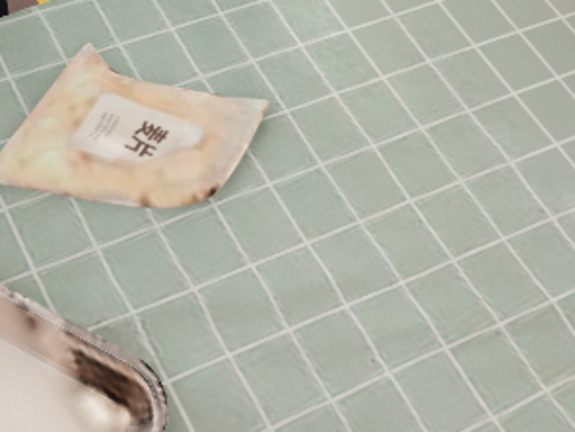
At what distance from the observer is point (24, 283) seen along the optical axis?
49.4 centimetres

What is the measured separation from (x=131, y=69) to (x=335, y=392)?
0.833 ft

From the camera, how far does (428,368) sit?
50.1 cm

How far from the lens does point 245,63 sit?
0.608 m

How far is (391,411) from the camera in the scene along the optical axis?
48.3 cm

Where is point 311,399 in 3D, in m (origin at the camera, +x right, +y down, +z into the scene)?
(0.013, 0.099, 0.480)

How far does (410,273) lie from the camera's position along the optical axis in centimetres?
53.4

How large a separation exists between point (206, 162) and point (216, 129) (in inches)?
0.97

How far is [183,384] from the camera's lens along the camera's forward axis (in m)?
0.474

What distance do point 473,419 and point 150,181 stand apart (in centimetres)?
22.8

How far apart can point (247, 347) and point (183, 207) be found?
0.099 m

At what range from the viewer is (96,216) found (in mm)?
525

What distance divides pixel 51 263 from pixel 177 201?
0.083 m

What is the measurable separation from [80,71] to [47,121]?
0.142ft

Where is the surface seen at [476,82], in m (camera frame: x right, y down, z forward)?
(0.127, -0.089, 0.627)

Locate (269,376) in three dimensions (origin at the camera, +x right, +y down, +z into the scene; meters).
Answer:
(-0.010, 0.087, 0.484)

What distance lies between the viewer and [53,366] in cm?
46.7

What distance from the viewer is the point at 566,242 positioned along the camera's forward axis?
0.563m
